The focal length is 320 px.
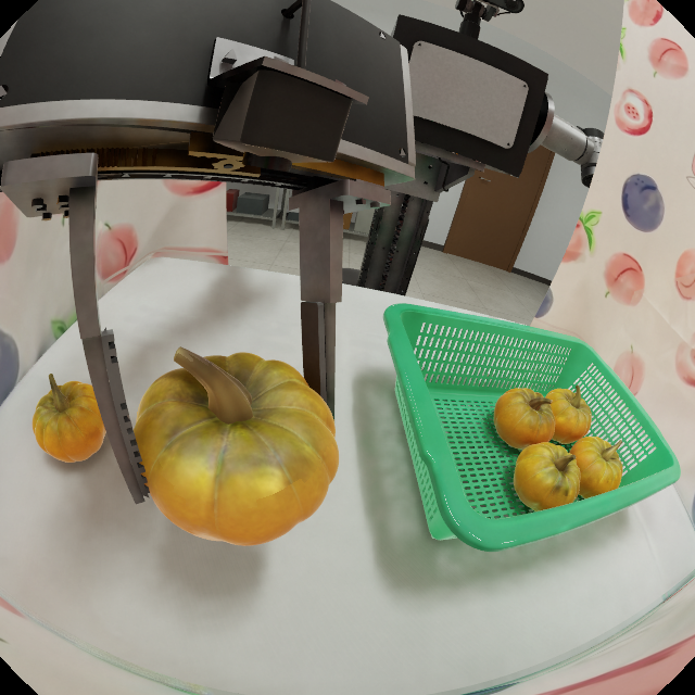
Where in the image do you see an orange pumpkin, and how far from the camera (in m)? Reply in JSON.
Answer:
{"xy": [529, 407], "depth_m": 0.311}

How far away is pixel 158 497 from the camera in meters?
0.08

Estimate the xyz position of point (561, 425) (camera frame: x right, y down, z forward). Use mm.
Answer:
(261, 95, 322)

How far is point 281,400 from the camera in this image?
0.11m

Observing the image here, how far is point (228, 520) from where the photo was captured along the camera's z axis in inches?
3.02

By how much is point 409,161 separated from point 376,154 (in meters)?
0.02

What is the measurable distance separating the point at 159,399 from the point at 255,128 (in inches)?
3.36

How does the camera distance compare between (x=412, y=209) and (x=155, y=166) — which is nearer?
(x=155, y=166)

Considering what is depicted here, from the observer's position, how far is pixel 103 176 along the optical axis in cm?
7.1

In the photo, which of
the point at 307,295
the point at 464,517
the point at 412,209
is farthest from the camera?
the point at 412,209

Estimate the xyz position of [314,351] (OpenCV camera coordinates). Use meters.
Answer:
(-0.013, 0.002, 0.126)

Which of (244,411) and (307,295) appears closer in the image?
(244,411)

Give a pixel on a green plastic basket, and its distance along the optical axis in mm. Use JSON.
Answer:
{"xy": [472, 525], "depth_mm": 149}

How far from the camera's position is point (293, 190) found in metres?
0.13

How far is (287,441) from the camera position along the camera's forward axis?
0.305 ft

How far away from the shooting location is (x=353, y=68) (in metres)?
0.09

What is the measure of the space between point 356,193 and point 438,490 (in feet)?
0.52

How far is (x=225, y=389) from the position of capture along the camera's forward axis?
0.300ft

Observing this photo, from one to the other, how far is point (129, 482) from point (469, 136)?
0.61 m
